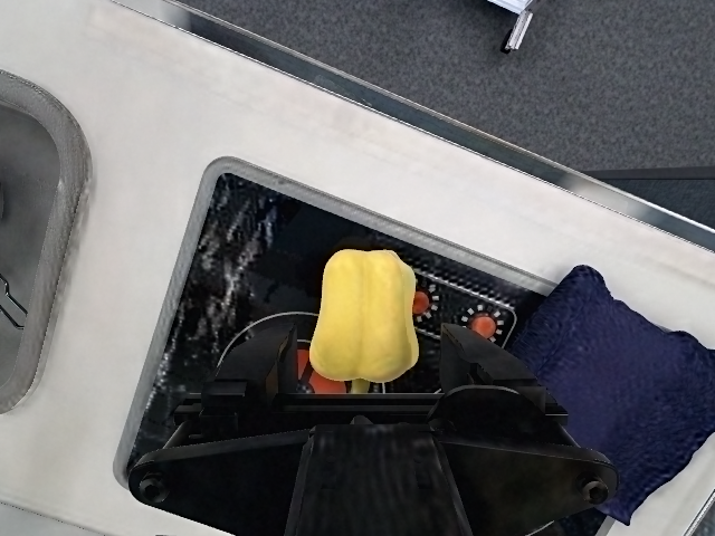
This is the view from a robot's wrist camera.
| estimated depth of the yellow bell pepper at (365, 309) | 16.0cm |
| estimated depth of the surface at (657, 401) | 19.1cm |
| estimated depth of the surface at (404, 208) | 19.5cm |
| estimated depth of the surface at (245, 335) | 20.3cm |
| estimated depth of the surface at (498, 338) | 20.4cm |
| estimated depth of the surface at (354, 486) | 6.5cm |
